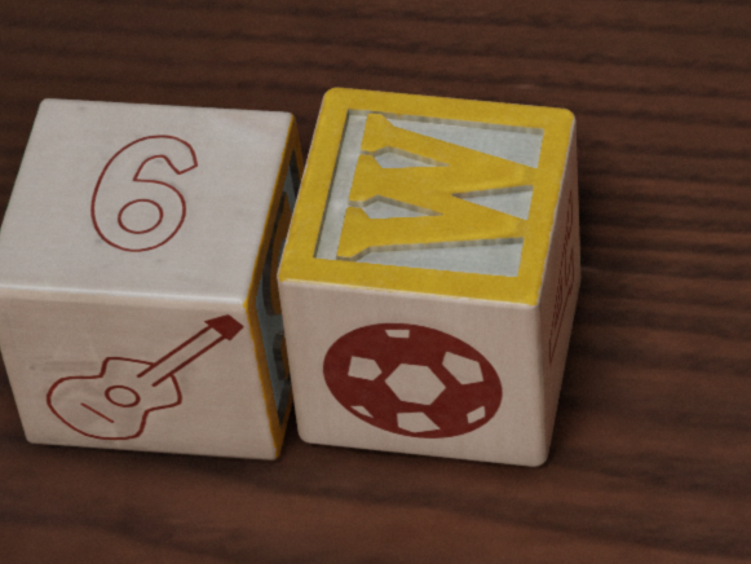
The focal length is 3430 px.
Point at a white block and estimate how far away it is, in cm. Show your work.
Pixel: (150, 280)
Edge pixels: (131, 450), (151, 104)
Apparent span = sqrt((151 - 131)^2 + (450 - 104)^2) = 347 px
Physical span: about 4.0 cm
Distance from the camera = focal length * physical span / apparent span = 3430 * 4.0 / 347 = 39.5 cm
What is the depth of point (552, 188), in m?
0.384
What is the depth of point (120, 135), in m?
0.395
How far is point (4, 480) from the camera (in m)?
0.399
